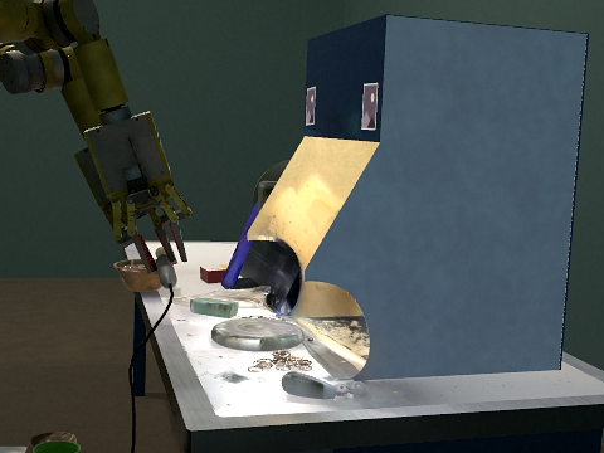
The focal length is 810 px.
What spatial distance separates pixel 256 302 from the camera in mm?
1318

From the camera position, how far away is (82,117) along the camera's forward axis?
1.237m

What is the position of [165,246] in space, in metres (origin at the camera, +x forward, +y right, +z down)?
(1.200, -0.201, 0.029)

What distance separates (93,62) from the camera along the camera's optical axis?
41.96 inches

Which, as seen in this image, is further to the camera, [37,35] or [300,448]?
[37,35]

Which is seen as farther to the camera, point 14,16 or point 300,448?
point 14,16

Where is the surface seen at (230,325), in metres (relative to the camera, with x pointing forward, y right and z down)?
(1.142, -0.100, 0.139)

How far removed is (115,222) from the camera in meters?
1.118

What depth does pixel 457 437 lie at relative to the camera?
0.872 metres

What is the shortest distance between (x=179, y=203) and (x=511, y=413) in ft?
1.723

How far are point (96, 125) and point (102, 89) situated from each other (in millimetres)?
167

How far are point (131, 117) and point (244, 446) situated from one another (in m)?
0.497

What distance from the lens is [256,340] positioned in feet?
3.525

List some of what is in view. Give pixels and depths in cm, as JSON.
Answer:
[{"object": "green marbled block", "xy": [200, 307], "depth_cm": 127.2}, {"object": "grey tapered block", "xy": [291, 379], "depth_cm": 89.6}]

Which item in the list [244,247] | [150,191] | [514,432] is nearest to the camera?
[514,432]

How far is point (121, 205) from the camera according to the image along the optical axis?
1.120 metres

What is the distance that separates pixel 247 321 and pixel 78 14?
1.555 ft

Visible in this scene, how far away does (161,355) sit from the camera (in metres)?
1.048
